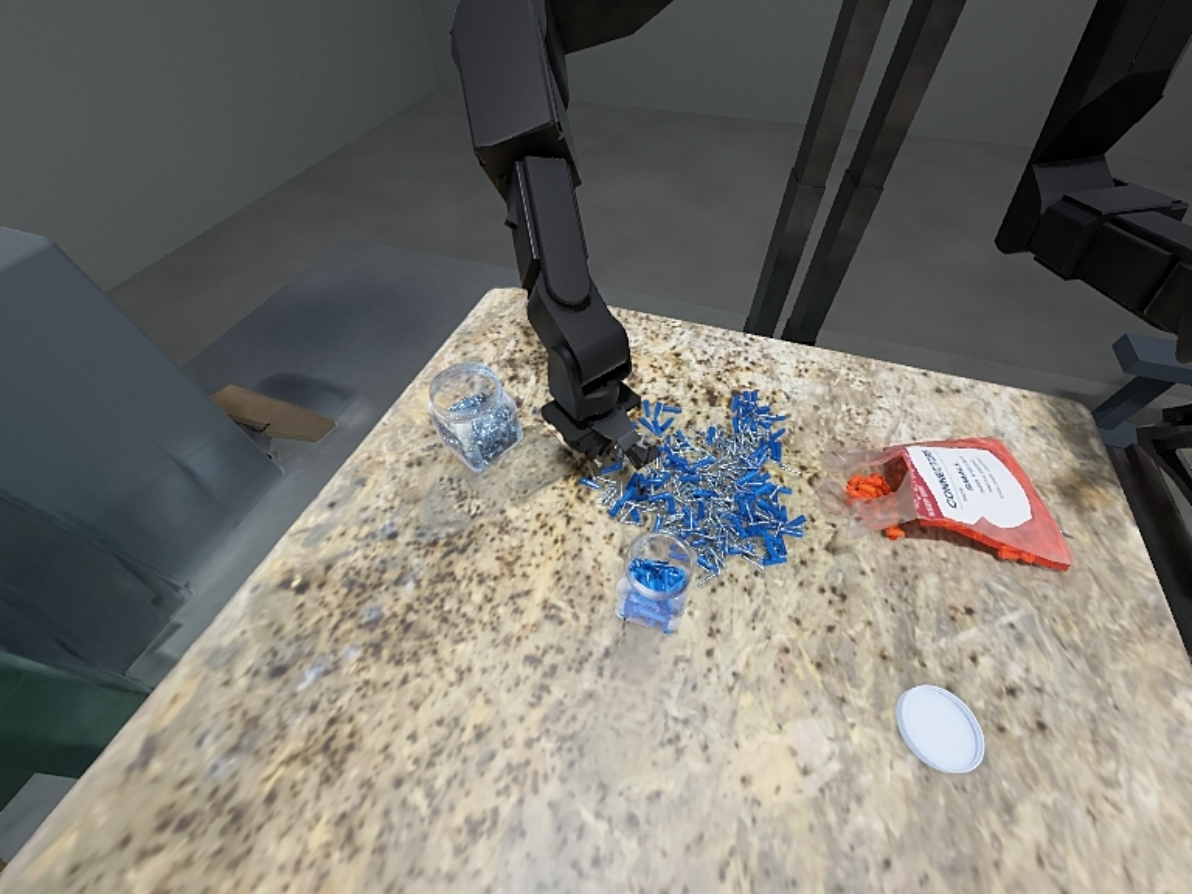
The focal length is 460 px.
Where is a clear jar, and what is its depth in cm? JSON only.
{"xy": [649, 613], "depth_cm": 45.7}
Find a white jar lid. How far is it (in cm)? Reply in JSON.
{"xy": [958, 739], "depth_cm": 42.9}
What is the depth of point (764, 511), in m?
0.56
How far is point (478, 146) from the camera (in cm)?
42.8
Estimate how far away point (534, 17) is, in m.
0.43
